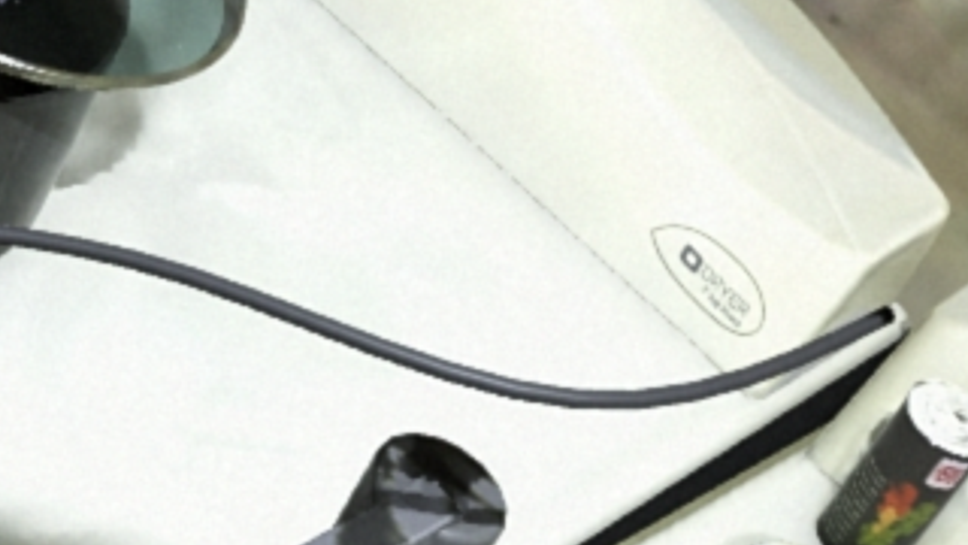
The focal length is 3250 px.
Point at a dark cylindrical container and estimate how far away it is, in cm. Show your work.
Pixel: (899, 492)
Opposite edges: (853, 466), (931, 524)
Span in the image = √((931 - 853)² + (524 - 466)²) = 97 px
True span ≈ 4.1 cm
Distance = focal length · true span / span in the image = 3250 · 4.1 / 97 = 137.4 cm
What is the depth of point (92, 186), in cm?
146.8
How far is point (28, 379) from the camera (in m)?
1.356
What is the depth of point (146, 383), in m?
1.380
